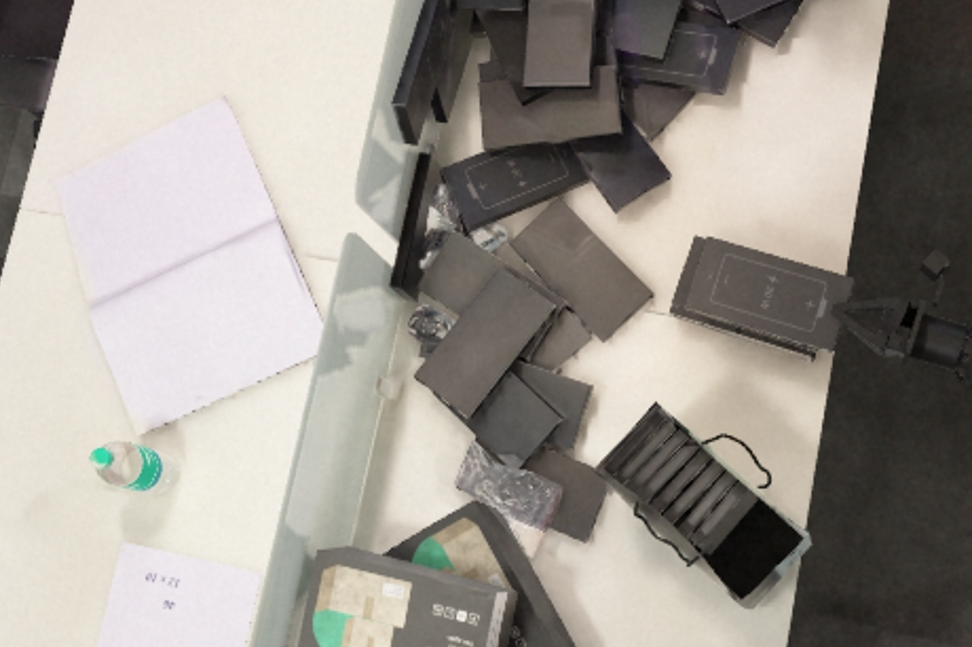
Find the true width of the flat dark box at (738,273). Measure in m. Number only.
0.10

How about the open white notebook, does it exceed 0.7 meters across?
no

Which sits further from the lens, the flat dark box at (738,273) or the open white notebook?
open white notebook

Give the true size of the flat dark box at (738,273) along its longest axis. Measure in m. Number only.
0.17

